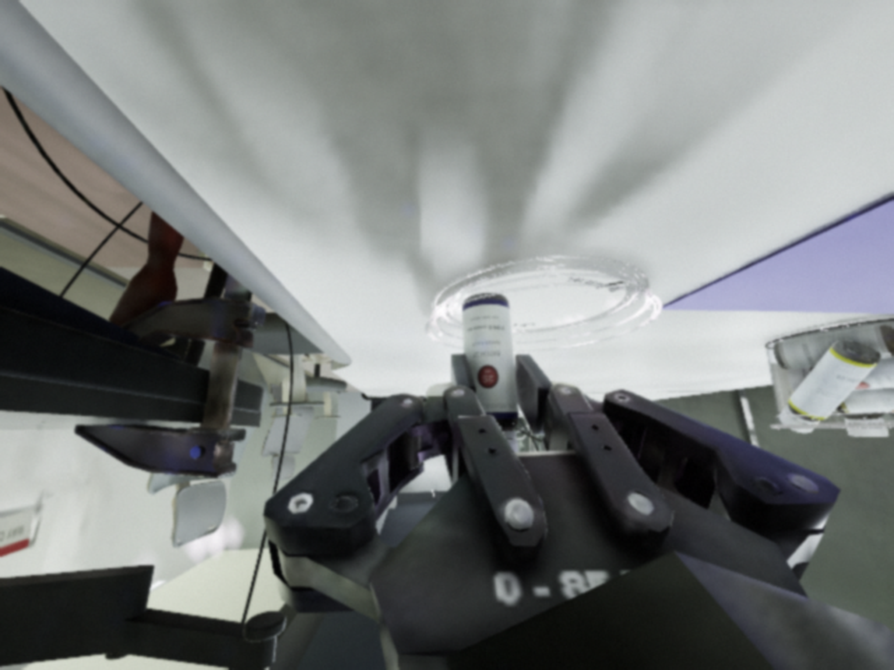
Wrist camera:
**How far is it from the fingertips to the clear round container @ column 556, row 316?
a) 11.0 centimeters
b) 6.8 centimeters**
b

